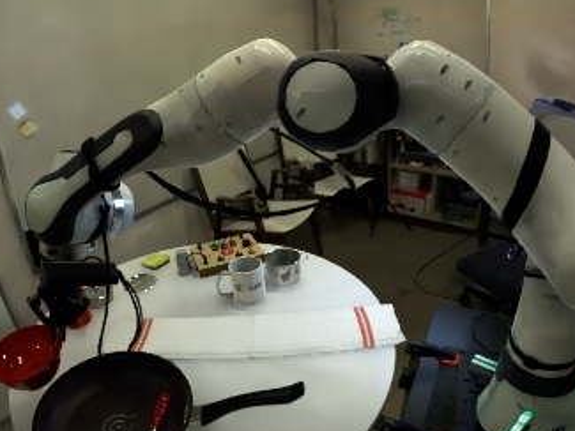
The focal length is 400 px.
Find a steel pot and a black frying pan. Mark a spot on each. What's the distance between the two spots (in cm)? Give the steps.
Steel pot: at (285, 272), depth ≈ 101.4 cm
Black frying pan: at (84, 410), depth ≈ 64.5 cm
Difference in the image plane ≈ 44.8 cm
Depth difference = 101.4 − 64.5 = 36.9 cm
Total distance = √(difference in the image plane² + depth difference²) = √(44.8² + 36.9²) = 58.0 cm
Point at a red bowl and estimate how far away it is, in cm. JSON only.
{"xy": [34, 361], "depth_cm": 62.1}
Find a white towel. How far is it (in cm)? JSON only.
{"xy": [282, 332], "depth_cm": 86.9}
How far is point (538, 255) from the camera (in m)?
0.37
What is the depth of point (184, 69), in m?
2.01
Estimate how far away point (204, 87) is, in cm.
43.8
